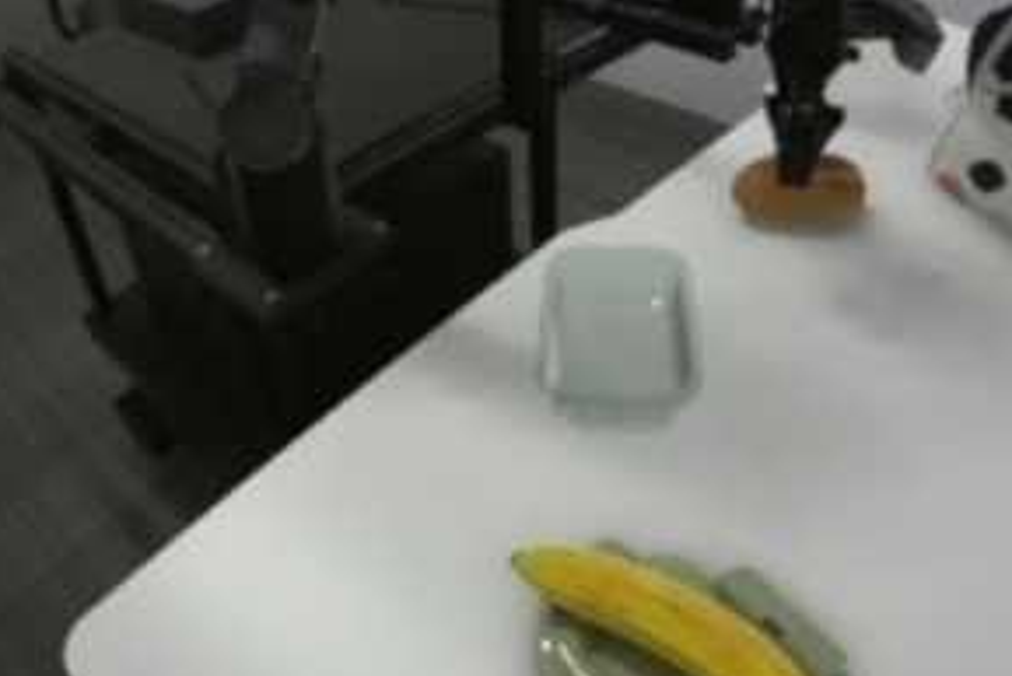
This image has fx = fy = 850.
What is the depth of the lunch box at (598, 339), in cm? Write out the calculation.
True size ≈ 9.8 cm
Endpoints: (539, 339), (699, 339)
Apparent size = 699 - 539 = 160 px
Depth = focal length * true size / apparent size = 850 * 9.8 / 160 = 52.1 cm
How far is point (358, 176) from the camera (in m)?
0.772
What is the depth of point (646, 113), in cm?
239.3
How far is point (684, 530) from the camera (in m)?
0.464
